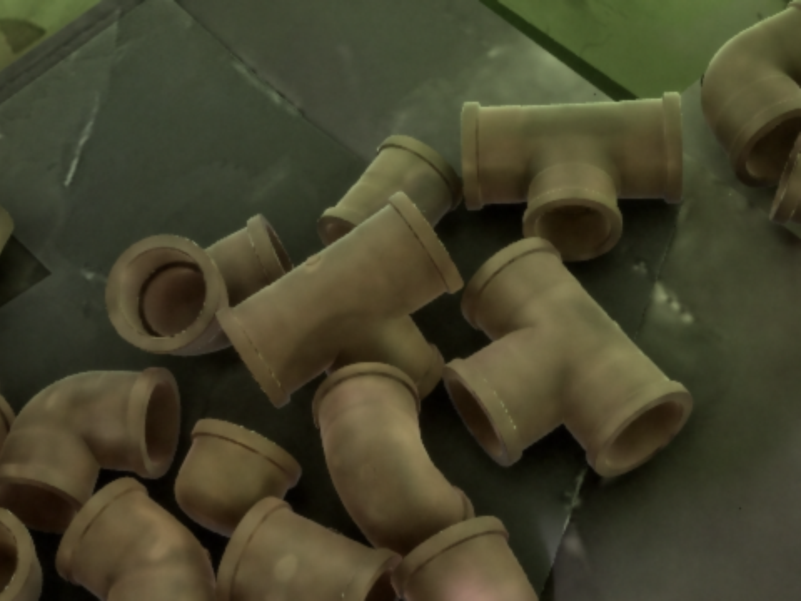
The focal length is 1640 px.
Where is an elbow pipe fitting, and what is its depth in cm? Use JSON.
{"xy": [95, 414], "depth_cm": 50.2}
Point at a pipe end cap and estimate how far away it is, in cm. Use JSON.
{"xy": [232, 479], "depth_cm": 48.1}
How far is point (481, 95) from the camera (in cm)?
58.4
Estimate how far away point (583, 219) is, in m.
0.54
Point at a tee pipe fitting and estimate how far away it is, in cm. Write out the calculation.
Location: (576, 162)
Endpoints: (462, 184), (682, 173)
Apparent size = √((682 − 462)² + (184 − 173)²) = 220 px
Actual size ≈ 6.9 cm
Depth = focal length × actual size / apparent size = 1640 × 6.9 / 220 = 51.4 cm
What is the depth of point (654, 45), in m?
0.67
